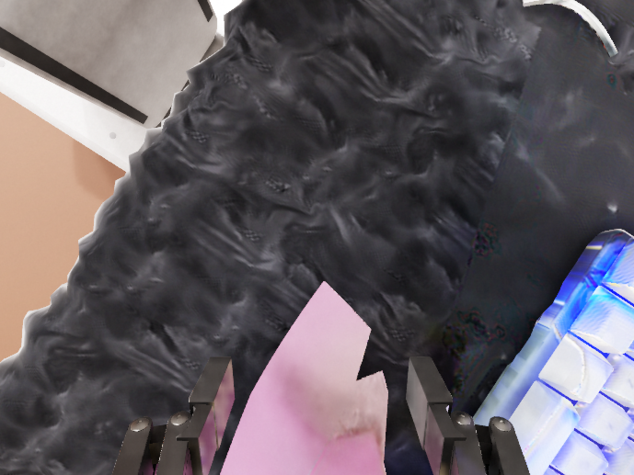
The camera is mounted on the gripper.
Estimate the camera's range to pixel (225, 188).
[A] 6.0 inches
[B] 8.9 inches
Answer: A
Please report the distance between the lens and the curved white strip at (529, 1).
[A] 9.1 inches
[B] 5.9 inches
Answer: B
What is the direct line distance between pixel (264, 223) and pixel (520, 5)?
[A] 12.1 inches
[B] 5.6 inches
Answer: B
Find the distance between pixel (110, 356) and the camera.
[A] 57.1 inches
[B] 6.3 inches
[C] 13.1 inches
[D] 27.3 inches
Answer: B
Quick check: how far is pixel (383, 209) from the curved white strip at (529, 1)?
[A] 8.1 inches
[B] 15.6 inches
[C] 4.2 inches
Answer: C
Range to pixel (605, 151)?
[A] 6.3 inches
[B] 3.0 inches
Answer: A
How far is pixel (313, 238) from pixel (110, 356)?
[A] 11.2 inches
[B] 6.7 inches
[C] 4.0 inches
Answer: C
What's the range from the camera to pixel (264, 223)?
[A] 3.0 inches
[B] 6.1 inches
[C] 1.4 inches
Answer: B
